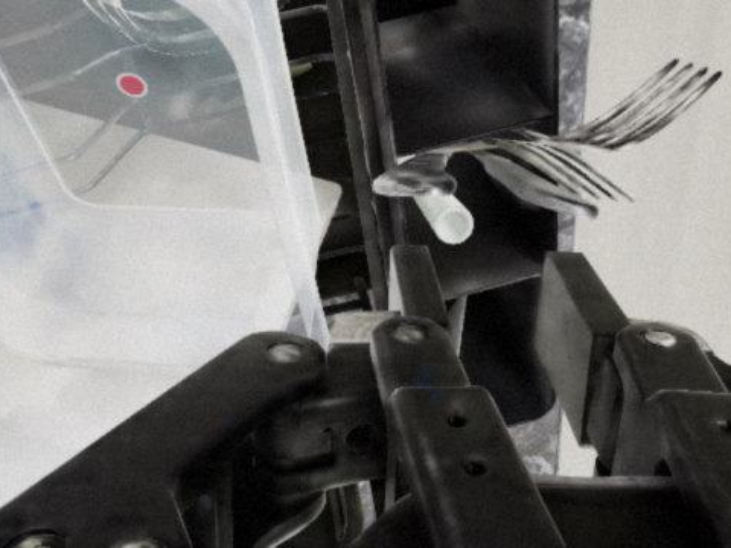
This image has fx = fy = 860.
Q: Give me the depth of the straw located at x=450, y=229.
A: 22.9 cm
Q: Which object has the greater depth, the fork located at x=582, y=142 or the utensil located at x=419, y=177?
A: The fork
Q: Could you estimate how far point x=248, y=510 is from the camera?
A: 12.3 cm
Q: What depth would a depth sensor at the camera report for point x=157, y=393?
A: 32.8 cm
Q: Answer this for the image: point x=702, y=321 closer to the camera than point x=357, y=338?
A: No
